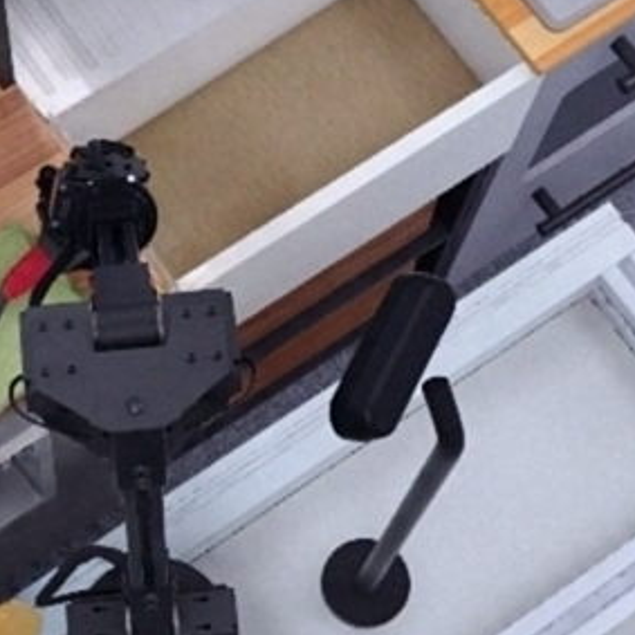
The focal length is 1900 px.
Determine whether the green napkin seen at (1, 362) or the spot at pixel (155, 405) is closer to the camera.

the spot at pixel (155, 405)

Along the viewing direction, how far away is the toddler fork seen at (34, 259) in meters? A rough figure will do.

around 1.3 m

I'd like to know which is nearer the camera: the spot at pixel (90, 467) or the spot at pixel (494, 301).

the spot at pixel (494, 301)

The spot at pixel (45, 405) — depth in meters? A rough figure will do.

around 0.9 m

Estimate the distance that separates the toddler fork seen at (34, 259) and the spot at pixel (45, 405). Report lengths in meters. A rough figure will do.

around 0.4 m

